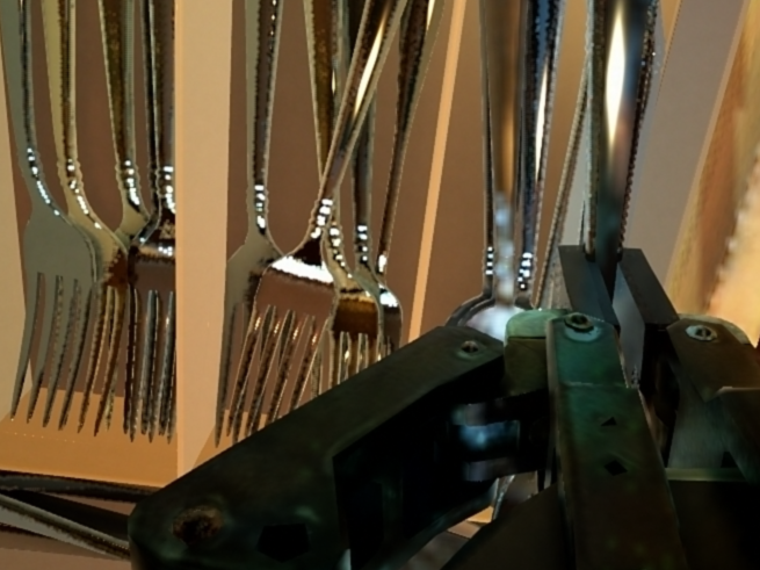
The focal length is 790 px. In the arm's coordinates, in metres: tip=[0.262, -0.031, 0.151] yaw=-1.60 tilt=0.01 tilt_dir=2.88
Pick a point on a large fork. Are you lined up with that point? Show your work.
Large fork: at (56, 240)
Spot straight below the gripper: (549, 156)
Gap right in the picture ≈ -0.165 m
Gap up in the picture ≈ -0.036 m
Picture right, in the arm's axes = (cos(yaw), sin(yaw)) = (cos(-1.60), sin(-1.60)) = (-0.029, -1.000)
Picture up, in the arm's axes = (-sin(yaw), cos(yaw)) = (1.000, -0.029)
Move = gap right × picture right + gap up × picture up = -0.165 × (-0.029, -1.000) + (-0.036) × (1.000, -0.029) = (-0.031, 0.166) m
Target = tip + move = (0.262, -0.031) + (-0.031, 0.166) = (0.231, 0.135) m
Length of the move = √((-0.031)² + 0.166²) = 0.169 m
Lined up (within 0.02 m)? 0.169 ≥ 0.02, so no
